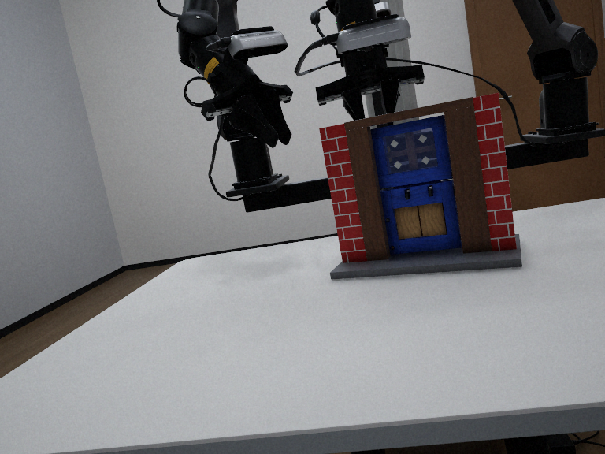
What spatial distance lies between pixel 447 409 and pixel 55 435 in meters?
0.267

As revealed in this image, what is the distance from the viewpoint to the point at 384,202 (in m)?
0.617

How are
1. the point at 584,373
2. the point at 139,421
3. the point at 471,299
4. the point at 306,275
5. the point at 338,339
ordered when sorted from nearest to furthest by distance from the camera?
the point at 584,373
the point at 139,421
the point at 338,339
the point at 471,299
the point at 306,275

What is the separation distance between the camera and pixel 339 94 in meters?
0.673

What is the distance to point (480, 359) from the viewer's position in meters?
0.342

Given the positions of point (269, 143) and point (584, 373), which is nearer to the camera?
point (584, 373)

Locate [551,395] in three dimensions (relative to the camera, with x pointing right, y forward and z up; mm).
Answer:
(144, 285, -97)

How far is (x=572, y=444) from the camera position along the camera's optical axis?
4.127ft

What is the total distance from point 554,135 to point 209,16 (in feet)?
2.086

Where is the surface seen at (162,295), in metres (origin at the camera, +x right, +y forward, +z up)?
(-0.196, 0.690, -0.095)

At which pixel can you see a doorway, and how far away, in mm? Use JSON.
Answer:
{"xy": [469, 133], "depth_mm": 548}

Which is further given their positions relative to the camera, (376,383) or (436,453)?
(436,453)

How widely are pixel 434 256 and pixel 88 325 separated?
16.89 inches

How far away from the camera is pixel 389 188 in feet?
2.054

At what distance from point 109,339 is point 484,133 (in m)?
0.468

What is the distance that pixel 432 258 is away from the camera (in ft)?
1.903

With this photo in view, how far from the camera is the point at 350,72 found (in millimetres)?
653

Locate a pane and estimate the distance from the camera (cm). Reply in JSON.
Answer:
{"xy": [397, 152], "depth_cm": 60.0}

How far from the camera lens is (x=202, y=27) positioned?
730 millimetres
